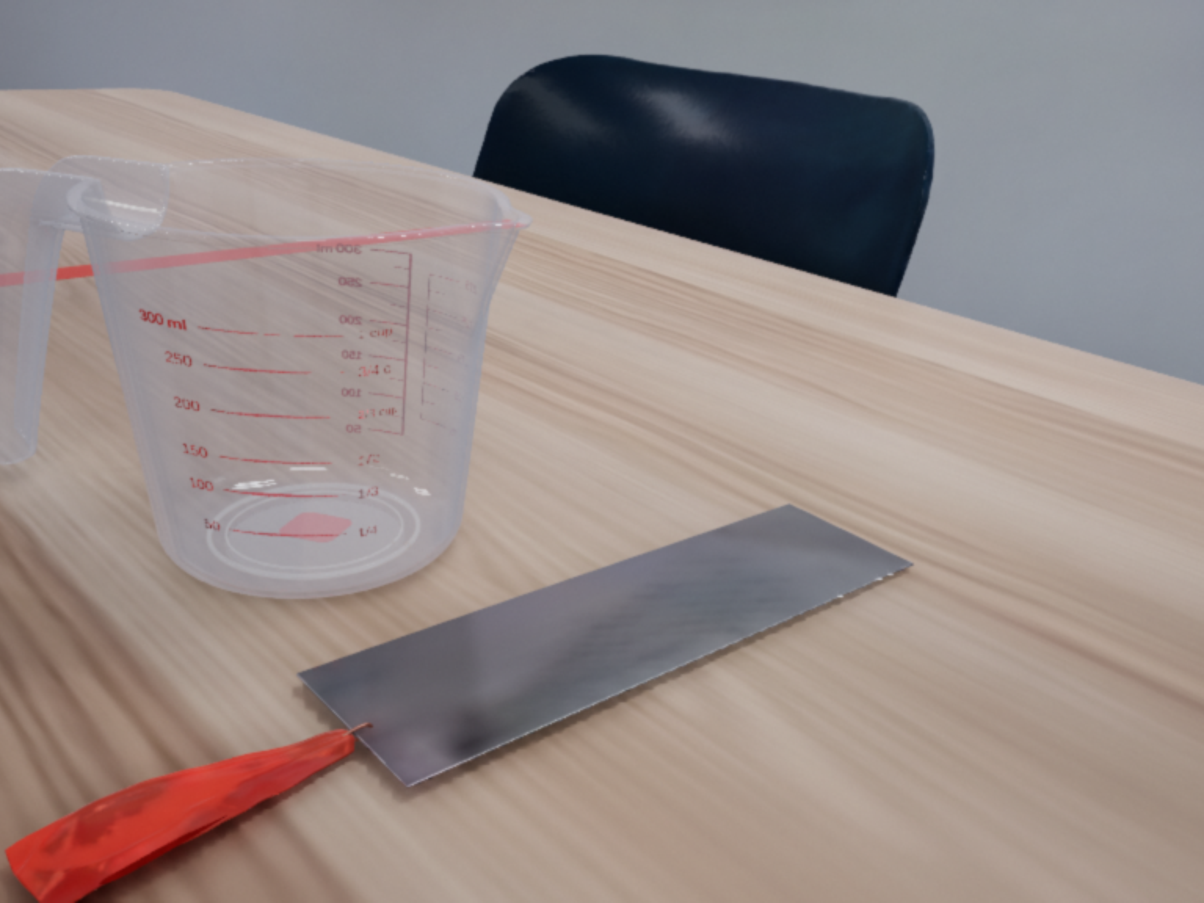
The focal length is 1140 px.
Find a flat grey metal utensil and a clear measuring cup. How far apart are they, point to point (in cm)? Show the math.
Flat grey metal utensil: at (631, 604), depth ≈ 26.7 cm
Clear measuring cup: at (345, 328), depth ≈ 23.0 cm
Offset in the image plane ≈ 8.3 cm
Depth offset = 26.7 − 23.0 = 3.7 cm
Total distance = √(offset in the image plane² + depth offset²) = √(8.3² + 3.7²) = 9.1 cm
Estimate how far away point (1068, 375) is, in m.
0.463
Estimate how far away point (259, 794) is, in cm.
19.8
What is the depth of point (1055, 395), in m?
0.438
